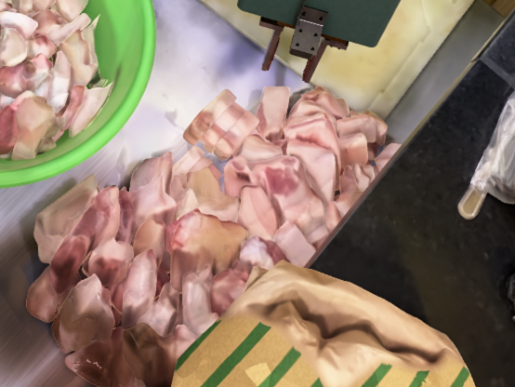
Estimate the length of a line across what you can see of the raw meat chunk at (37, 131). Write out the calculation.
Actual size ≈ 6.4 cm
Endpoints: (37, 155), (38, 96)
Apparent size = sqrt((38 - 37)^2 + (155 - 96)^2) = 59 px
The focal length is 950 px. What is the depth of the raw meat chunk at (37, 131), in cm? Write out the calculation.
Depth = focal length * actual size / apparent size = 950 * 6.4 / 59 = 103.1 cm
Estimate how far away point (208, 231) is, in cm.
97.3
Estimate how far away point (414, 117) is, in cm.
114.2
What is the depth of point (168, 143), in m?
1.096
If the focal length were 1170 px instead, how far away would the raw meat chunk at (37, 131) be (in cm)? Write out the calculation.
Depth = focal length * actual size / apparent size = 1170 * 6.4 / 59 = 126.9 cm
